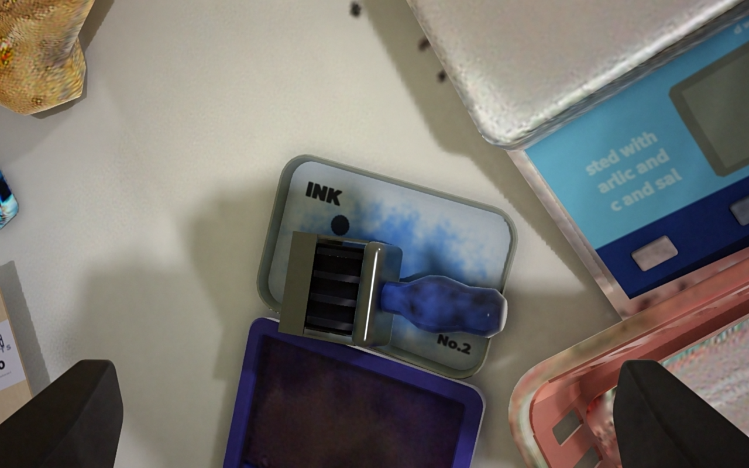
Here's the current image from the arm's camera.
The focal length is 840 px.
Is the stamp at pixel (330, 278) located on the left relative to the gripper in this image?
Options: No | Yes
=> Yes
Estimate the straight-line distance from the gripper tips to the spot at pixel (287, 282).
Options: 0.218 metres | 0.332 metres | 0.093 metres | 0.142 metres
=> 0.218 metres
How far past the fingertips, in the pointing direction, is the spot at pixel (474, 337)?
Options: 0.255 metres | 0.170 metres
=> 0.170 metres
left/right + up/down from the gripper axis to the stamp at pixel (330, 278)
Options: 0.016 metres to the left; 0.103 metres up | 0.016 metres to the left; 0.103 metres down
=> 0.016 metres to the left; 0.103 metres down
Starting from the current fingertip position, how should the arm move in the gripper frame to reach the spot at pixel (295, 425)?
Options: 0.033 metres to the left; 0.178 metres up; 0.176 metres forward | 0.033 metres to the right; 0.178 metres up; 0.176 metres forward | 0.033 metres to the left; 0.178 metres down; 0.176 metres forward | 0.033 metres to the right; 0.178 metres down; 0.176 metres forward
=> 0.033 metres to the left; 0.178 metres down; 0.176 metres forward
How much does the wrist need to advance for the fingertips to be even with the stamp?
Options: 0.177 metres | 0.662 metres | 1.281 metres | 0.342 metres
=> 0.177 metres
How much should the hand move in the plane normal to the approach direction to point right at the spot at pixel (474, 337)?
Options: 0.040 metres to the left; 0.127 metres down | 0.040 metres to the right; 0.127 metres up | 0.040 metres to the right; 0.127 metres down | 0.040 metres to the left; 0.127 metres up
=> 0.040 metres to the right; 0.127 metres down
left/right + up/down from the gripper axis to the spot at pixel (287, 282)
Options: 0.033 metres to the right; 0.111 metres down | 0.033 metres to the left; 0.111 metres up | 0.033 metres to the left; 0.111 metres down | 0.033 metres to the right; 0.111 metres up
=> 0.033 metres to the left; 0.111 metres down
